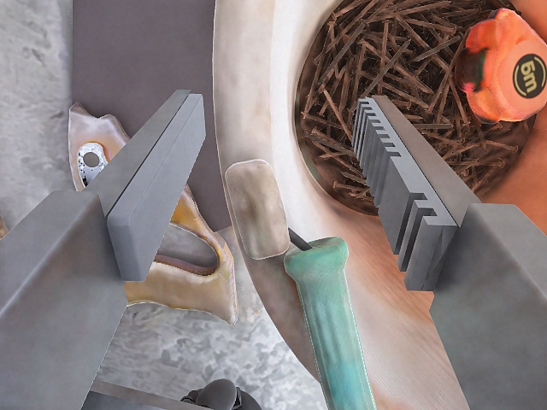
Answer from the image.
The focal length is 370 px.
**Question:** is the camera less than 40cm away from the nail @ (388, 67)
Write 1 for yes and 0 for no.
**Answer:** 1

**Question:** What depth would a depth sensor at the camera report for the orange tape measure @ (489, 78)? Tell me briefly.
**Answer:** Approximately 24.9cm.

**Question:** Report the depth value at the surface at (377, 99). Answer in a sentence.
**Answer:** Its depth is about 9.1cm.

